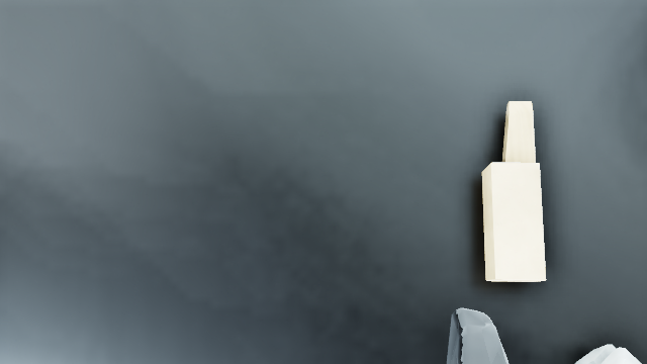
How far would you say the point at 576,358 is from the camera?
165 millimetres

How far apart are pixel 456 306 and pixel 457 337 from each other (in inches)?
2.67

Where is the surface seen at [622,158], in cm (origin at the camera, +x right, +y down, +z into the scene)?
(9.0, -0.7, 17.6)

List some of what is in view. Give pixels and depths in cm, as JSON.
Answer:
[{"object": "cream tapered block", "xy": [513, 233], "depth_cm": 16.1}]

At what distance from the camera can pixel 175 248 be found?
178 millimetres

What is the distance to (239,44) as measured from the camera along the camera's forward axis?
0.189 meters

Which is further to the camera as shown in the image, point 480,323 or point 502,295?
point 502,295

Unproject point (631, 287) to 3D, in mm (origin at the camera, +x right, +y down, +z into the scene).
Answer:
(89, 31, 168)

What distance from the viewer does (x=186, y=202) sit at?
0.591ft

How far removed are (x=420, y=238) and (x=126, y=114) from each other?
10.1 cm

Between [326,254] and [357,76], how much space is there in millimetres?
57

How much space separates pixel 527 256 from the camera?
15.9cm

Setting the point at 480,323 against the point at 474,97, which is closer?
the point at 480,323

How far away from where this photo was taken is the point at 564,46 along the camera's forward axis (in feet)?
0.602

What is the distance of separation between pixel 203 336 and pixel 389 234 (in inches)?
2.48

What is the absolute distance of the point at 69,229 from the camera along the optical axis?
18.0 cm

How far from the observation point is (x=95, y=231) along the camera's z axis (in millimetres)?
180
